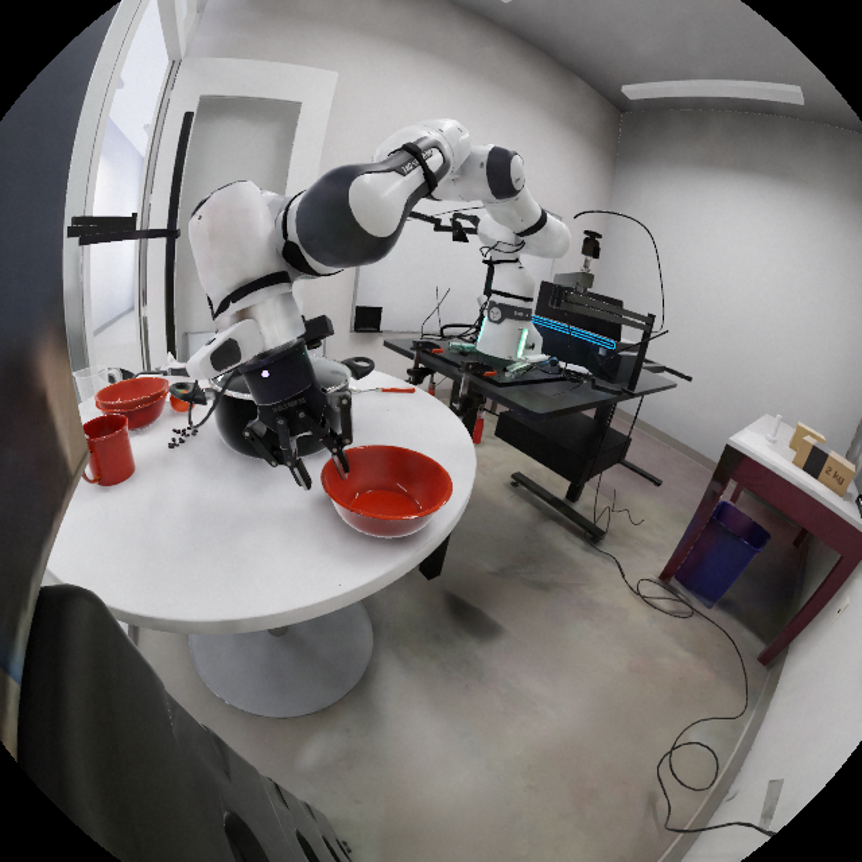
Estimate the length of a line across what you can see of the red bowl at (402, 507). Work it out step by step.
Real size: about 15.1 cm
Edge pixels: (324, 490), (452, 490)
Apparent size = 452 - 324 = 128 px
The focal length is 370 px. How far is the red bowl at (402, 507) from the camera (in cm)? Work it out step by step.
Distance from the camera = focal length * real size / apparent size = 370 * 15.1 / 128 = 43.6 cm
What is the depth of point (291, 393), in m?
0.346
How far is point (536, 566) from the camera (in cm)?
140.9
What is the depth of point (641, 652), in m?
1.008
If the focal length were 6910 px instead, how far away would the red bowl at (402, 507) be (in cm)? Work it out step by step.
Distance from the camera = focal length * real size / apparent size = 6910 * 15.1 / 128 = 815.2 cm
